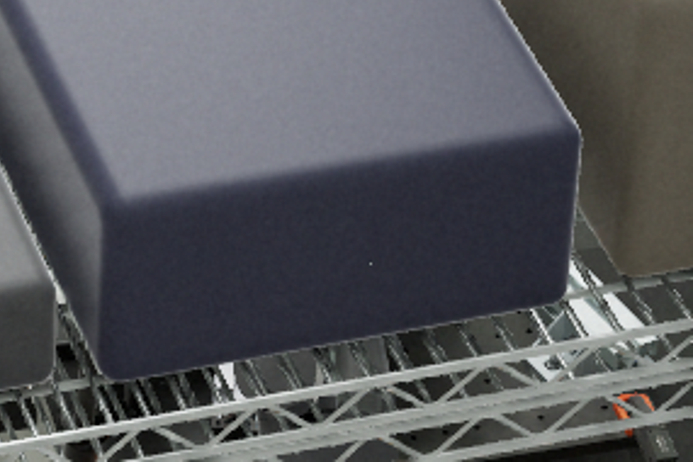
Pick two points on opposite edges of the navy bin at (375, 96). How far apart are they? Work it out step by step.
True size: about 29.6 cm
Edges: (2, 163), (539, 67)
Size in the image = sqrt((539 - 2)^2 + (163 - 67)^2) = 546 px
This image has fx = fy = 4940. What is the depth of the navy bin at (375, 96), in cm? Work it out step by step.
Depth = focal length * true size / size in the image = 4940 * 29.6 / 546 = 267.8 cm
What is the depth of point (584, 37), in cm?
262.3
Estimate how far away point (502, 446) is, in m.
2.619
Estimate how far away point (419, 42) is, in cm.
261.1
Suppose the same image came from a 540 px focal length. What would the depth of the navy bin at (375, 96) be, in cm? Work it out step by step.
Depth = focal length * true size / size in the image = 540 * 29.6 / 546 = 29.3 cm
